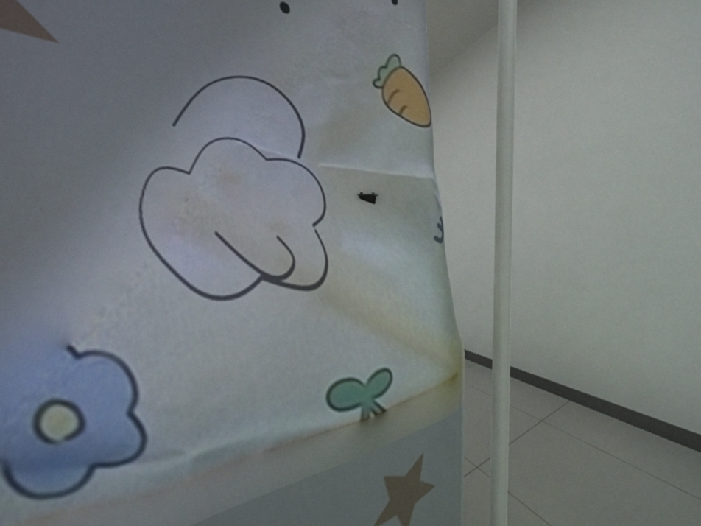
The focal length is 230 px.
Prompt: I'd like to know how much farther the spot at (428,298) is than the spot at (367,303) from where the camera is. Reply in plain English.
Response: About 0.045 m.

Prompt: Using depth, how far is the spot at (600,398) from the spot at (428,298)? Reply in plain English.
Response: It comes to 1.894 m.

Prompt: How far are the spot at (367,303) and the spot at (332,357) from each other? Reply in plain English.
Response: The distance is about 0.072 m.

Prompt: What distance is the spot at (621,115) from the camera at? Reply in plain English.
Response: About 1.347 m from the camera.

